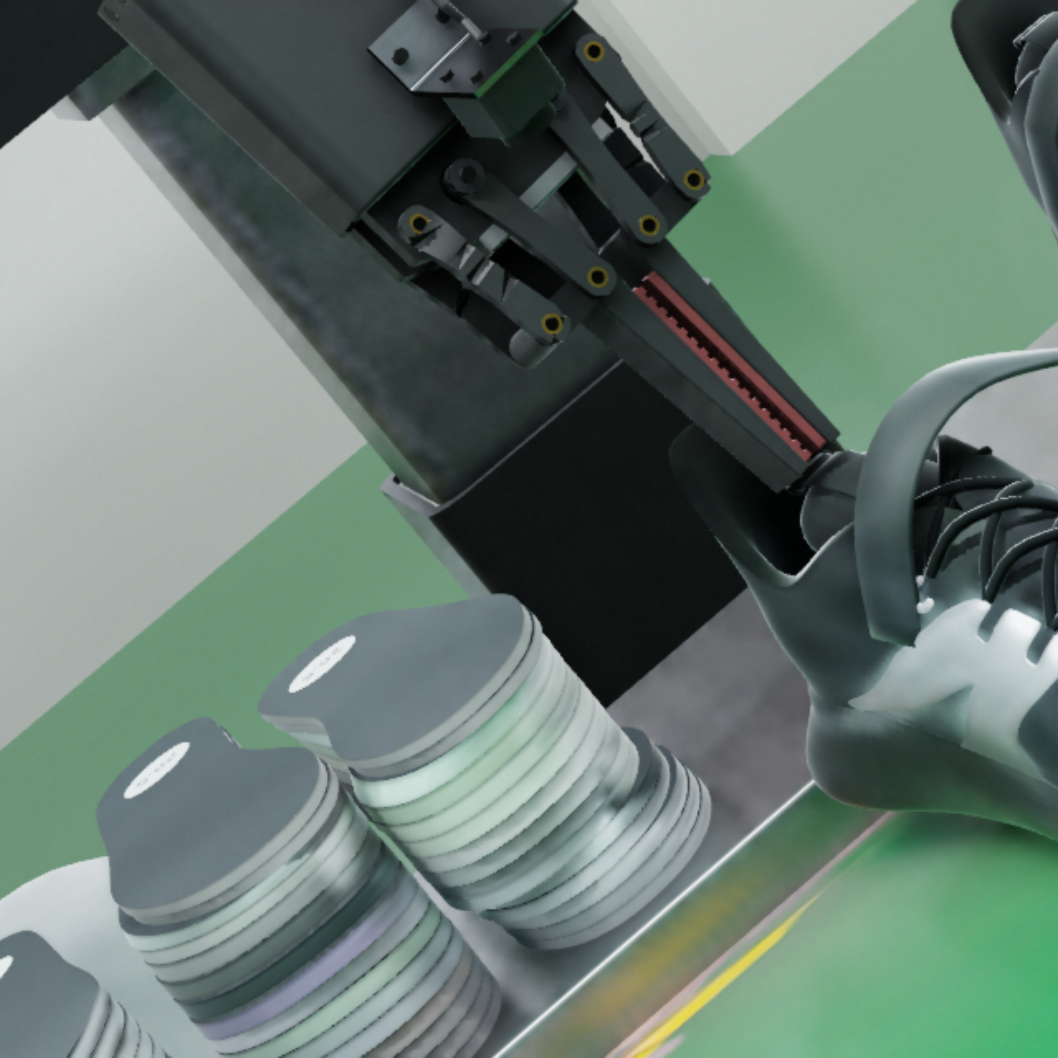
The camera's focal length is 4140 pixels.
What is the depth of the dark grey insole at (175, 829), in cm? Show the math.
Real size ≈ 6.9 cm
Edge pixels: (110, 884), (275, 747)
Apparent size = sqrt((275 - 110)^2 + (884 - 747)^2) = 214 px
Depth = focal length * real size / apparent size = 4140 * 6.9 / 214 = 133.5 cm
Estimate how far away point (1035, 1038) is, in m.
1.066
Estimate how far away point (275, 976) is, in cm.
125.5
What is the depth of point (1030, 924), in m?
1.130
